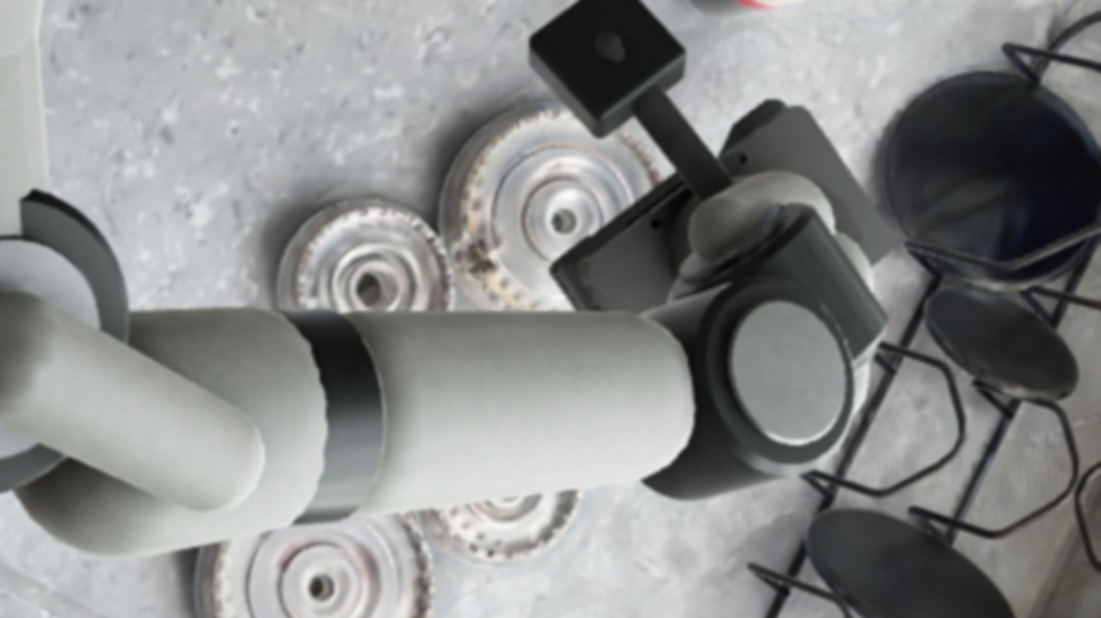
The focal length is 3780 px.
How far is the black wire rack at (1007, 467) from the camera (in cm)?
155.2
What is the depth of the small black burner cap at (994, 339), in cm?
152.9
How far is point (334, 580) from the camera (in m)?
1.48
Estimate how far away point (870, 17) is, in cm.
157.2
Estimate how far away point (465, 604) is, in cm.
151.3
